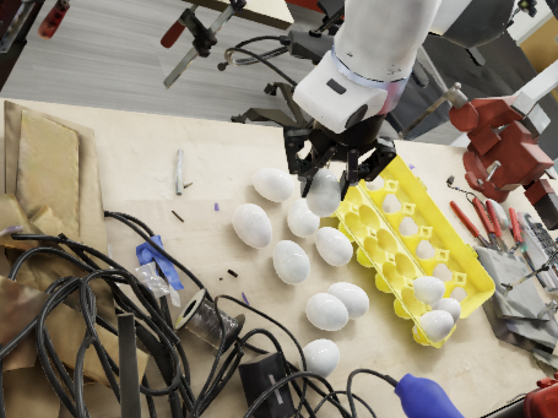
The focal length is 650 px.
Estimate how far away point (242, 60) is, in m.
0.87
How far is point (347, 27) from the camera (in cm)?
63.5
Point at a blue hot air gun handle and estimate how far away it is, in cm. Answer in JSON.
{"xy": [433, 399], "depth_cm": 79.0}
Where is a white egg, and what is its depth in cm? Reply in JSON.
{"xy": [328, 191], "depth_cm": 81.1}
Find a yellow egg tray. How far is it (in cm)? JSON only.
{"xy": [397, 248], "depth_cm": 102.7}
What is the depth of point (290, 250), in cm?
84.2
